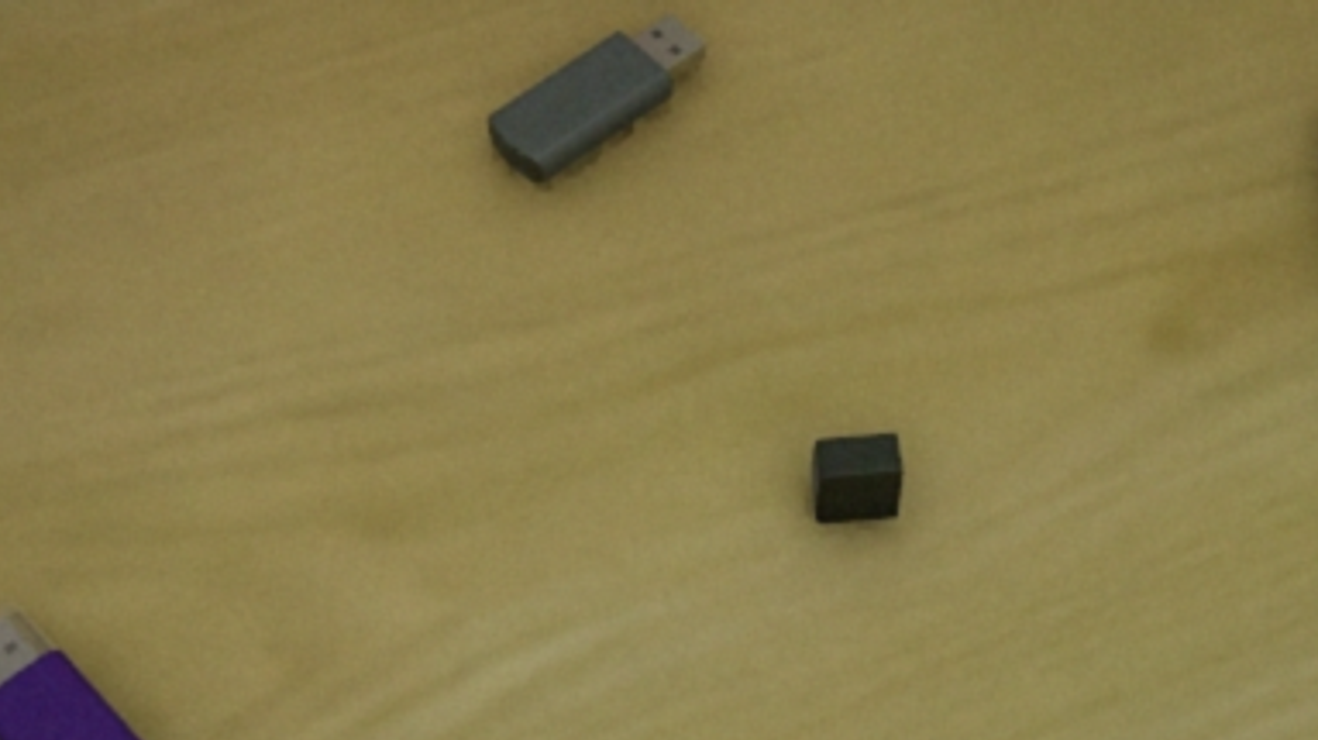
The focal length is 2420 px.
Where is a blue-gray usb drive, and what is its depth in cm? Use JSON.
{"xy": [569, 108], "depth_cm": 51.1}
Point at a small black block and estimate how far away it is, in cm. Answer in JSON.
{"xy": [851, 480], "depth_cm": 46.1}
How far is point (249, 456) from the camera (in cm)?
47.8
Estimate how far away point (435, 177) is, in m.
0.513
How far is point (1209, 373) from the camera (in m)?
0.497
